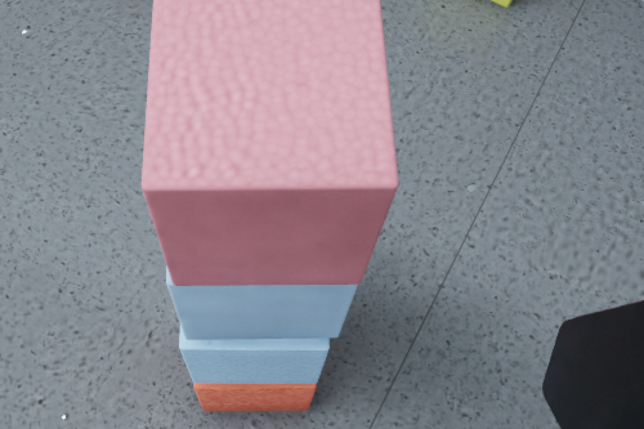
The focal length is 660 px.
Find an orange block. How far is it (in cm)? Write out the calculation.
Location: (284, 396)
Opposite edges: (197, 396), (312, 397)
Size in pixels = sqrt((312 - 197)**2 + (397 - 396)**2) = 115 px
True size ~ 5.4 cm
Distance from the camera = focal length * true size / size in pixels = 660 * 5.4 / 115 = 31.0 cm
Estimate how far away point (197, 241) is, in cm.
16.1
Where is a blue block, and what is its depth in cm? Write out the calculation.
Location: (296, 352)
Opposite edges: (181, 354), (323, 365)
Size in pixels = sqrt((323 - 181)**2 + (365 - 354)**2) = 142 px
True size ~ 5.6 cm
Distance from the camera = focal length * true size / size in pixels = 660 * 5.6 / 142 = 26.0 cm
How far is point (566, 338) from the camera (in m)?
0.080
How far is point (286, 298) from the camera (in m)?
0.202
